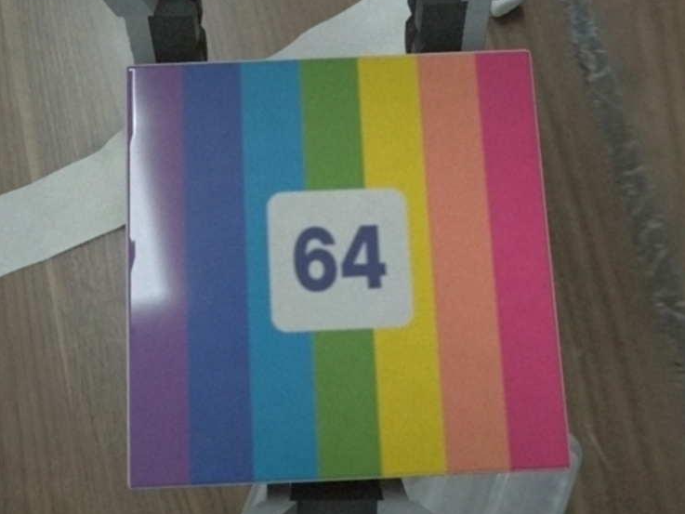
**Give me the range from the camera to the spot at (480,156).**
Maybe 12.9 cm.

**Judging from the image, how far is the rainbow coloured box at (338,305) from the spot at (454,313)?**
It comes to 2.2 cm.

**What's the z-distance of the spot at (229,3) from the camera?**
Close to 40.8 cm.

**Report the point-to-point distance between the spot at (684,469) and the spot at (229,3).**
About 40.1 cm.

